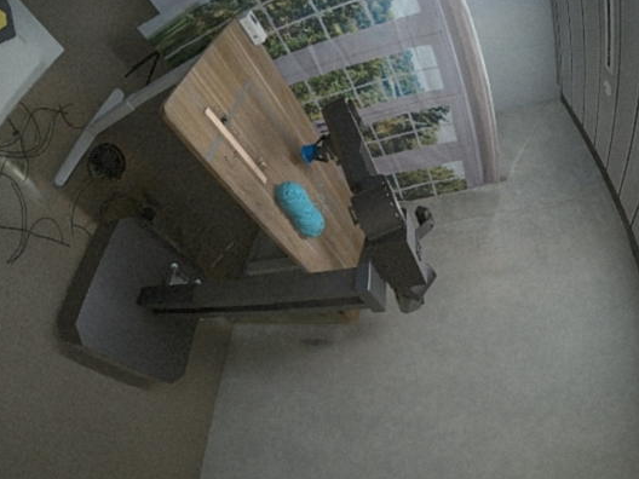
Question: what depth is the turquoise yarn @ 304,212 at
Answer: 135cm.

Question: Which object lies further away from the lens, the hanger @ 249,165 or the round black fan @ 105,168?
Answer: The round black fan.

Question: How much distance separates the camera from the white box @ 247,18?
Answer: 123cm.

Question: Can you see whether pixel 303,434 or pixel 218,207 is farther from the camera?
Answer: Pixel 218,207.

Question: Please tell me the depth of pixel 140,332 as seen from the camera.
Answer: 136cm.

Question: Tell me how far into the scene pixel 361,235 sits, measured from the camera.
Answer: 218cm.

